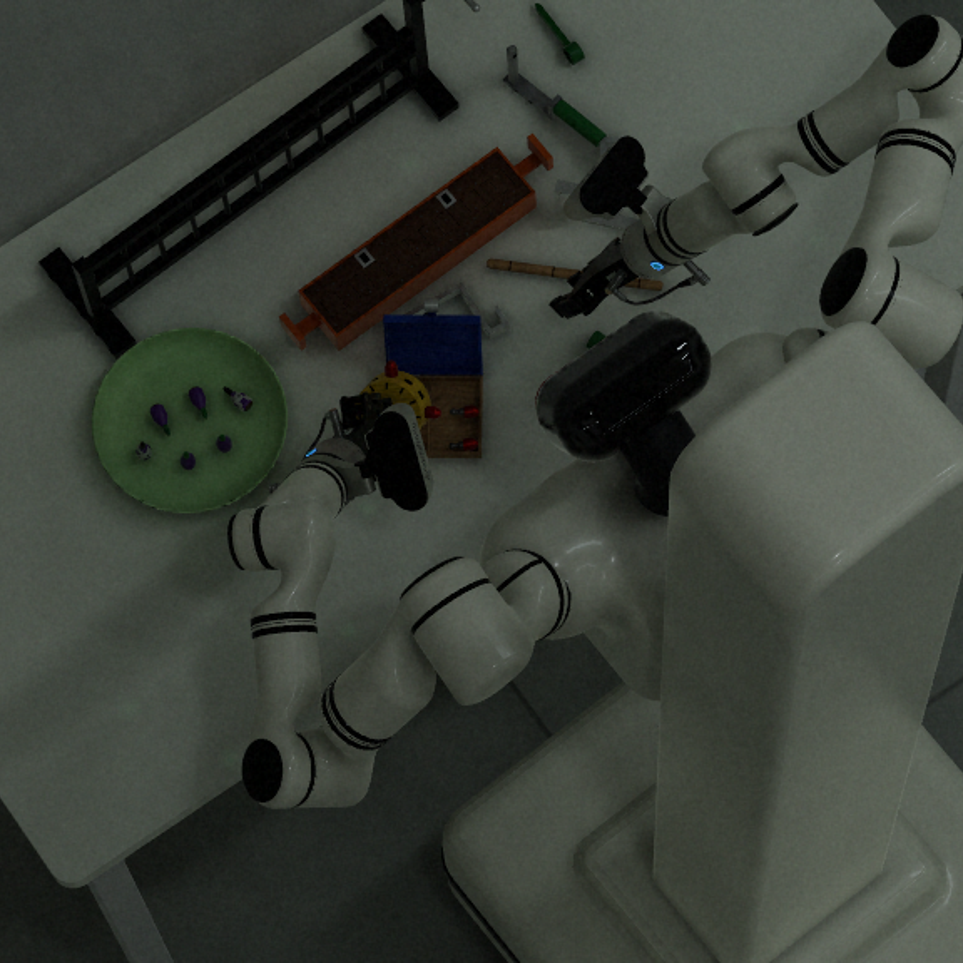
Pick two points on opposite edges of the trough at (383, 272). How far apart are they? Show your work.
Actual size ≈ 32.7 cm
Edges: (292, 339), (549, 152)
Apparent size = √((549 - 292)² + (339 - 152)²) = 318 px
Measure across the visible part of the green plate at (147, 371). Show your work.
Actual size ≈ 19.5 cm
Edges: (91, 420), (287, 420)
Apparent size = 287 - 91 = 196 px
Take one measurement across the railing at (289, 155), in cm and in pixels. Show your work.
Actual size ≈ 44.0 cm
Edges: (76, 310), (427, 56)
Apparent size = √((427 - 76)² + (310 - 56)²) = 433 px
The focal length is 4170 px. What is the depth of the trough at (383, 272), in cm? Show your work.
Distance = focal length × actual size / apparent size = 4170 × 32.7 / 318 = 428.8 cm
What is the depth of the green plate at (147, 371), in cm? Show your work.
Distance = focal length × actual size / apparent size = 4170 × 19.5 / 196 = 414.9 cm
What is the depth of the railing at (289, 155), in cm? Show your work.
Distance = focal length × actual size / apparent size = 4170 × 44.0 / 433 = 423.7 cm
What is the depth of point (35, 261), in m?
4.243
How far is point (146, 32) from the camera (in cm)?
405.8
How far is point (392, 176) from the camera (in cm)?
427.1
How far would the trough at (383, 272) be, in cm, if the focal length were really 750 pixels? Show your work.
Distance = focal length × actual size / apparent size = 750 × 32.7 / 318 = 77.1 cm
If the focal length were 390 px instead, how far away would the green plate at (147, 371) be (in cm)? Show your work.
Distance = focal length × actual size / apparent size = 390 × 19.5 / 196 = 38.8 cm
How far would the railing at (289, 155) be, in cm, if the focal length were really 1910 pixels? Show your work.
Distance = focal length × actual size / apparent size = 1910 × 44.0 / 433 = 194.1 cm
